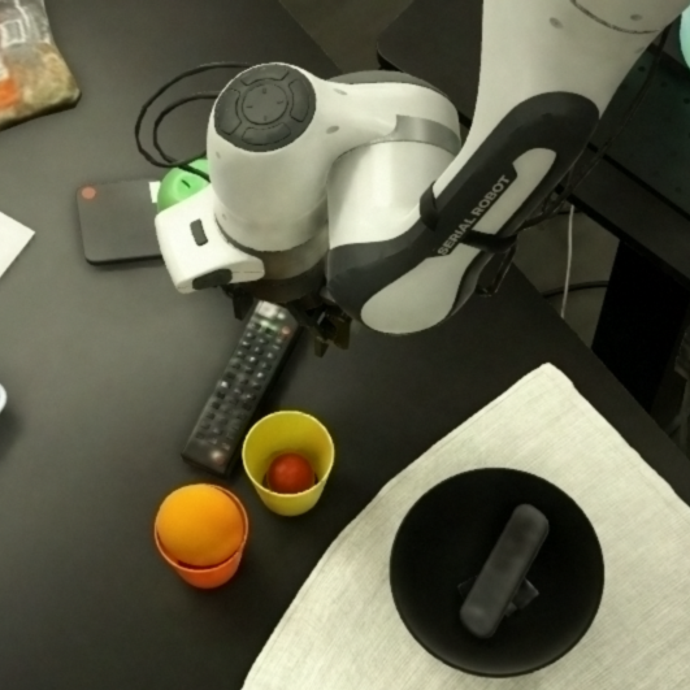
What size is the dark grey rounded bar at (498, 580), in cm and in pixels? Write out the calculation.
True size ≈ 11.6 cm
Edges: (470, 632), (537, 509)
Size in pixels = √((537 - 470)² + (632 - 509)²) = 140 px
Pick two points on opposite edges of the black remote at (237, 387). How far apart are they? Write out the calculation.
True size ≈ 4.8 cm
Edges: (219, 378), (267, 402)
Size in pixels = √((267 - 219)² + (402 - 378)²) = 54 px
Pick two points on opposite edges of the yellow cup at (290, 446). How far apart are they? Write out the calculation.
True size ≈ 9.0 cm
Edges: (267, 506), (304, 413)
Size in pixels = √((304 - 267)² + (506 - 413)²) = 100 px
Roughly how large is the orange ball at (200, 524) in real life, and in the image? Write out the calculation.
True size ≈ 7.1 cm
Edges: (157, 524), (242, 524)
Size in pixels = 242 - 157 = 85 px
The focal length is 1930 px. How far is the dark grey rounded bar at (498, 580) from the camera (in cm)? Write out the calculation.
Depth = focal length · true size / size in pixels = 1930 · 11.6 / 140 = 159.9 cm
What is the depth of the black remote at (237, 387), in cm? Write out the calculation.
Depth = focal length · true size / size in pixels = 1930 · 4.8 / 54 = 171.6 cm
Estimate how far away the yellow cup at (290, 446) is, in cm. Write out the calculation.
Depth = focal length · true size / size in pixels = 1930 · 9.0 / 100 = 173.7 cm
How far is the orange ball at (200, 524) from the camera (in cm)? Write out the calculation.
Depth = focal length · true size / size in pixels = 1930 · 7.1 / 85 = 161.2 cm
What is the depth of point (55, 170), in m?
1.851
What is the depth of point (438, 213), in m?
1.237
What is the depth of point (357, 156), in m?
1.325
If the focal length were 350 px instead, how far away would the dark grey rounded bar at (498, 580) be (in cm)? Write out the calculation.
Depth = focal length · true size / size in pixels = 350 · 11.6 / 140 = 29.0 cm
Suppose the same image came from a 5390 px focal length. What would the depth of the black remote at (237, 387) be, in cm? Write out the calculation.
Depth = focal length · true size / size in pixels = 5390 · 4.8 / 54 = 479.1 cm
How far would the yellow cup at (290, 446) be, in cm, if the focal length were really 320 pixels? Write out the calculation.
Depth = focal length · true size / size in pixels = 320 · 9.0 / 100 = 28.8 cm
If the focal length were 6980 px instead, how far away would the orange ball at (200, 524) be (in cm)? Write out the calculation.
Depth = focal length · true size / size in pixels = 6980 · 7.1 / 85 = 583.0 cm
